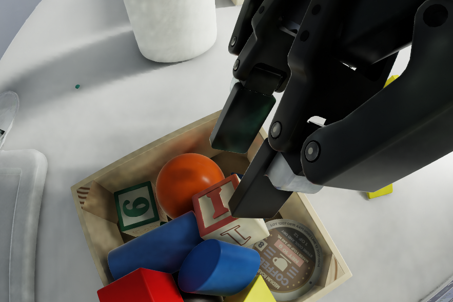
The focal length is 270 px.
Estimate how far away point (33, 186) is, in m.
0.184
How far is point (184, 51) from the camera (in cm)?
24.0
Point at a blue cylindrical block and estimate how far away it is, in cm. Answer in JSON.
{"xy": [230, 267], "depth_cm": 12.6}
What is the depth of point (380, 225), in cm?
21.8
